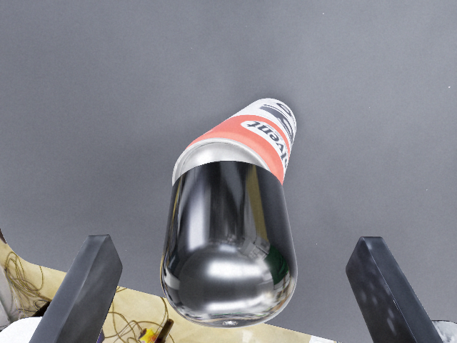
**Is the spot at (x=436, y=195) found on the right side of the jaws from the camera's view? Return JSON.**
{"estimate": true}

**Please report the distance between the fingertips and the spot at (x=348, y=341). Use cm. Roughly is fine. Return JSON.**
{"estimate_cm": 32}

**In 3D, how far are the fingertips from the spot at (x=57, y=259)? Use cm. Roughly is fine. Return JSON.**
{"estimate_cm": 45}

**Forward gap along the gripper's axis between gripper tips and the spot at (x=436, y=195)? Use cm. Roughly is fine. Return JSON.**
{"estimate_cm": 9}

